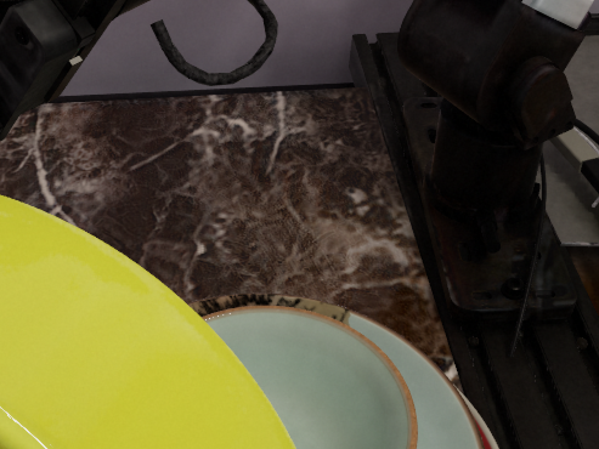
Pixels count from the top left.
Question: The spot at (459, 128) or the spot at (388, 437), which one's closer?
Answer: the spot at (388, 437)

Question: Camera distance of the spot at (156, 381)?
Answer: 8.4 cm

Question: Work out how far the spot at (310, 98) is from the camera's viewpoint.
Answer: 72.3 cm

Question: Work out which of the spot at (546, 101) and the spot at (137, 217) is closer to the camera.
Answer: the spot at (546, 101)

Question: How far away from the viewer does the spot at (142, 384) sit?
Answer: 8.2 cm

Question: what's the real distance the spot at (156, 381) to the spot at (142, 384)
Answer: 0.2 cm

